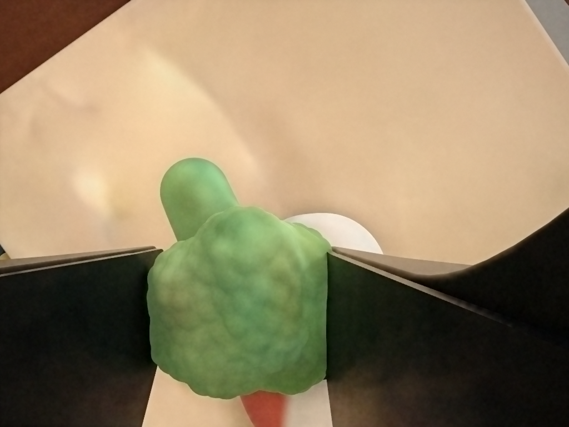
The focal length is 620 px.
What's the z-distance of the point at <264, 132> from the camera? Answer: Looks like 6.3 inches.
depth of the green broccoli toy at <239, 333> Answer: 3.3 inches.
What's nearer the camera in this picture, the point at <365, 284> or the point at <495, 246>? Answer: The closer one is the point at <365, 284>.
what is distance between the green broccoli toy at <239, 333> and the point at <365, 284> Answer: approx 1.2 inches
I'm wondering how far the point at <447, 242> is from the point at <173, 105>. Answer: Around 3.1 inches.
So how far away from us is the point at <249, 87> in this picture? Answer: The camera is 6.3 inches from the point at <249, 87>.
How far does the point at <495, 246> sit from the point at <264, 132>? Answer: About 2.7 inches, straight-line.
